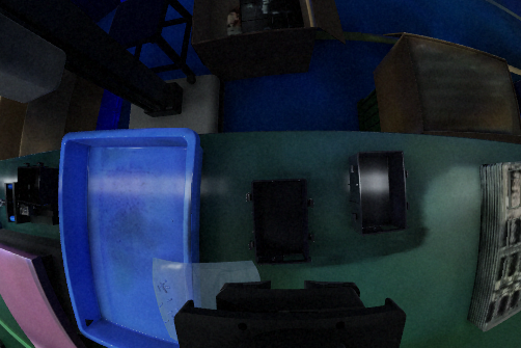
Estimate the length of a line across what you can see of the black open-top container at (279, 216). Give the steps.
True span ~ 12.6 cm
Opposite edges: (278, 178), (282, 263)
Span in pixels = sqrt((282 - 278)**2 + (263 - 178)**2) = 85 px
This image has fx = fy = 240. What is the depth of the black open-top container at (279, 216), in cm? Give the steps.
Distance from the camera = focal length * true span / span in pixels = 240 * 12.6 / 85 = 35.6 cm
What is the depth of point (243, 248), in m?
0.385
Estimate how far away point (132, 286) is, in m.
0.378
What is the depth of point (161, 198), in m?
0.380
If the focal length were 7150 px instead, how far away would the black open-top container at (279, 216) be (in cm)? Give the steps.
Distance from the camera = focal length * true span / span in pixels = 7150 * 12.6 / 85 = 1059.9 cm
